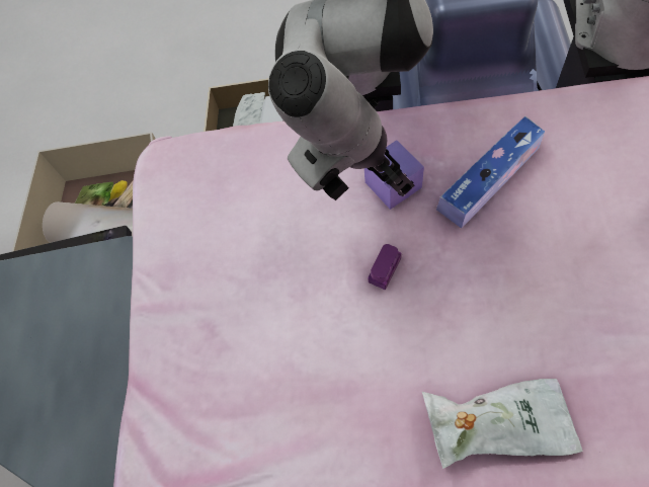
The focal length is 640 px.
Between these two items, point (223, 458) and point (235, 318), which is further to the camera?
point (235, 318)

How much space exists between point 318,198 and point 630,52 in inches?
23.31

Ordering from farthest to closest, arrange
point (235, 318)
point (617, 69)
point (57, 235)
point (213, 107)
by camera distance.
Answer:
point (213, 107)
point (57, 235)
point (617, 69)
point (235, 318)

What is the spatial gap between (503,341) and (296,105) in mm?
506

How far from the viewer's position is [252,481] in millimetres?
927

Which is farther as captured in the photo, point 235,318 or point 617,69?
point 617,69

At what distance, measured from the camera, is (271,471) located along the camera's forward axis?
0.931 m

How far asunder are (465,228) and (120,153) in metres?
1.087

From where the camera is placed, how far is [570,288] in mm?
1005

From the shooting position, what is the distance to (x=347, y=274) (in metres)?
1.048

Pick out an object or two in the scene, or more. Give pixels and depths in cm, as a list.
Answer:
- purple toy block [387, 262]: 100.9 cm
- blue cookie box [483, 186]: 103.1 cm
- snack bag [499, 417]: 89.0 cm

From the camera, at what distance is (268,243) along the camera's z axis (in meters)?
1.085

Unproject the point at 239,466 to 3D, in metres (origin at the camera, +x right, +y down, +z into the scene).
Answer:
(-0.123, 0.318, 0.940)

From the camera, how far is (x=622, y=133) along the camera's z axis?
3.633 feet

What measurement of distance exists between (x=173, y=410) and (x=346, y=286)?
0.327m

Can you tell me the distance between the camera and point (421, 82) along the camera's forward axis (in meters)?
1.385

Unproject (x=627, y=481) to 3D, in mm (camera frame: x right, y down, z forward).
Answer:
(397, 312, 885)

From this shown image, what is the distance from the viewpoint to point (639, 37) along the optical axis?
1.082m
